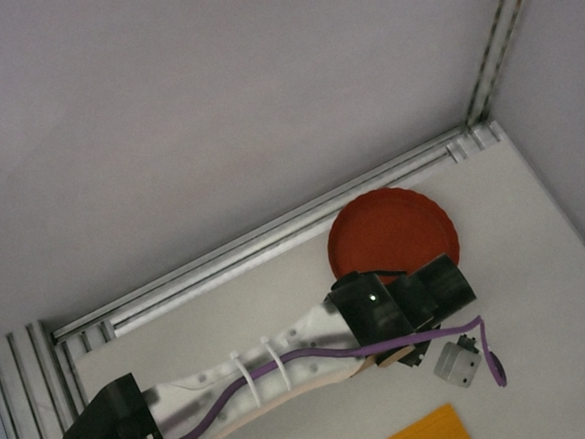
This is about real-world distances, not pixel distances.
What is the distance between the point at [408, 411] and the point at [323, 79], measured point to point?
approx. 44.0 centimeters
Please report the distance between the lens and the point at [297, 215].
approx. 103.6 centimeters
The point at [258, 411] is it farther from camera than the point at [408, 411]? (Y/N)
N
Depth reading at the point at [42, 341]?
approx. 95.2 centimeters
